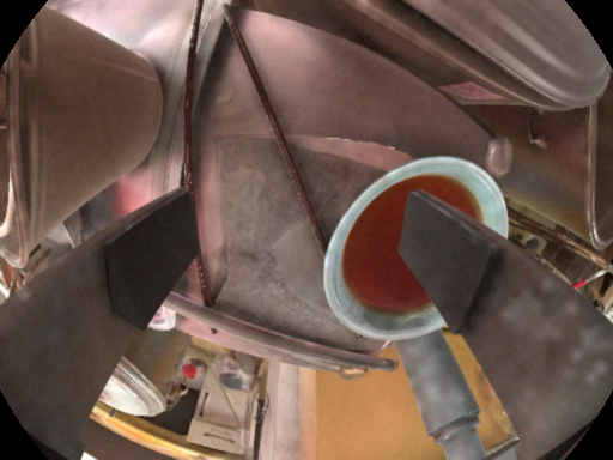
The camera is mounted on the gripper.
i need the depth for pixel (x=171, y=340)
40.8 centimetres.
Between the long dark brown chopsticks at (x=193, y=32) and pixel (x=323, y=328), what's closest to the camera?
The long dark brown chopsticks at (x=193, y=32).
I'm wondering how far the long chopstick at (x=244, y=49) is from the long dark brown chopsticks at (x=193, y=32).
4.4 centimetres.
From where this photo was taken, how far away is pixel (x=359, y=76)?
16.3 centimetres.
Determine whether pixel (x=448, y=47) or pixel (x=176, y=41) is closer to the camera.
Pixel (x=448, y=47).
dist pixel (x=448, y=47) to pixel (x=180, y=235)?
19.2 centimetres.
